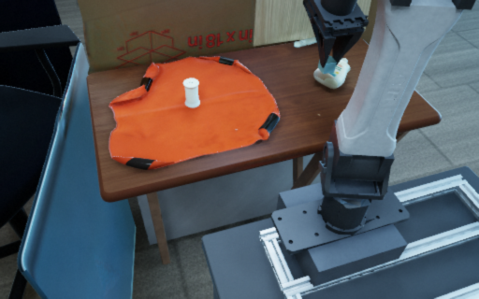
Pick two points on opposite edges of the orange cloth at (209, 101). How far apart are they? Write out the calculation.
True span: about 30.0 cm
Opposite edges: (116, 125), (266, 88)
Apparent span = sqrt((266 - 116)^2 + (125 - 88)^2) = 154 px
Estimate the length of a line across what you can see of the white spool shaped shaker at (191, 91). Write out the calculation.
True span: about 5.4 cm
Opposite edges: (191, 78), (192, 107)
Apparent span = sqrt((192 - 191)^2 + (107 - 78)^2) = 29 px
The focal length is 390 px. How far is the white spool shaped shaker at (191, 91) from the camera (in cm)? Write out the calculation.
Distance from the camera = focal length * true span / apparent span = 390 * 5.4 / 29 = 72.6 cm
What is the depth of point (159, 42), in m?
0.826
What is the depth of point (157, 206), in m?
1.099
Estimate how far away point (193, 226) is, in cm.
133.1
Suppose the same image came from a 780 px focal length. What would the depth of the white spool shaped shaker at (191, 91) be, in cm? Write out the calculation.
Distance from the camera = focal length * true span / apparent span = 780 * 5.4 / 29 = 145.2 cm
